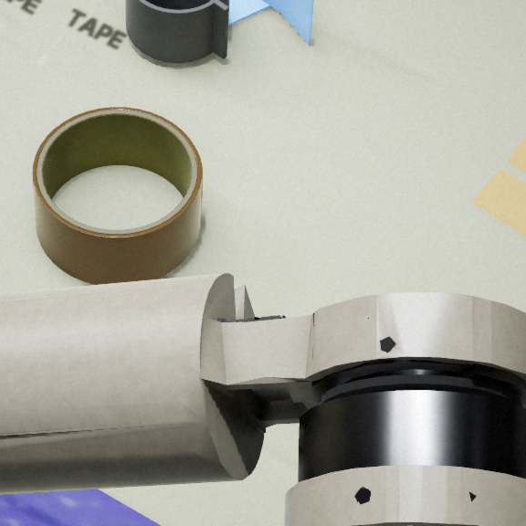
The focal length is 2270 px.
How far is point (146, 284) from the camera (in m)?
0.758
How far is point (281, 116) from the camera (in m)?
1.417
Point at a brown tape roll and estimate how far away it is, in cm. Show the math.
Location: (59, 236)
Edges: (33, 200), (202, 189)
Size in the image = √((202 − 33)² + (200 − 189)²) = 169 px
Actual size ≈ 9.8 cm
Depth = focal length × actual size / size in the image = 2270 × 9.8 / 169 = 131.6 cm
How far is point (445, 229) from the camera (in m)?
1.366
